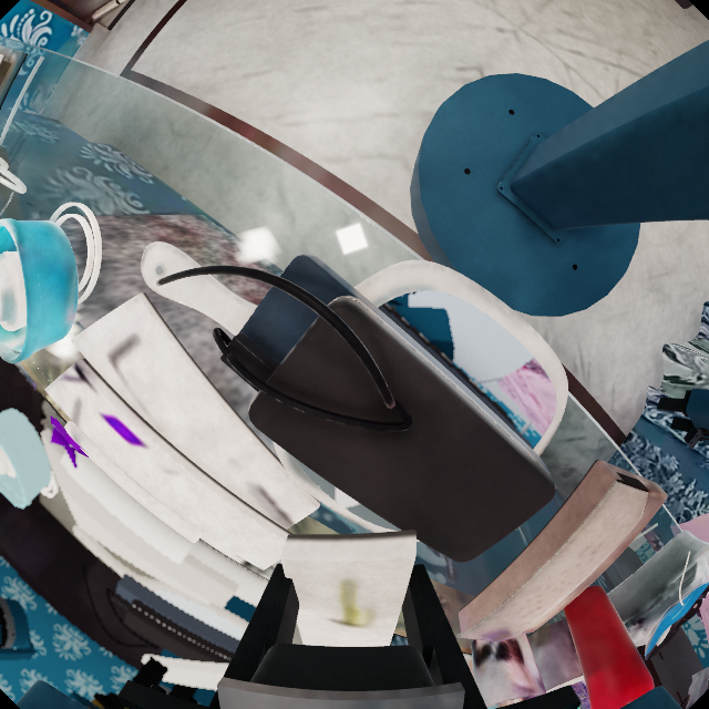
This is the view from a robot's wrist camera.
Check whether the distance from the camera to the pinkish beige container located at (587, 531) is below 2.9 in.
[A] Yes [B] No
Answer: B
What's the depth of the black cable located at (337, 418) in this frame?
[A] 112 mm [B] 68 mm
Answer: A
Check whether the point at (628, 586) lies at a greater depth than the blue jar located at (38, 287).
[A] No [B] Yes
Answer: B
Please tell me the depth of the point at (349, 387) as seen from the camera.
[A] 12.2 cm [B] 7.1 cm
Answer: A
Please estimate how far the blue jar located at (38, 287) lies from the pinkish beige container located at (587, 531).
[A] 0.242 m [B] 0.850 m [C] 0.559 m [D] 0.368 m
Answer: D
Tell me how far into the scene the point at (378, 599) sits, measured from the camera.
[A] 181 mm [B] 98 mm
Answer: B
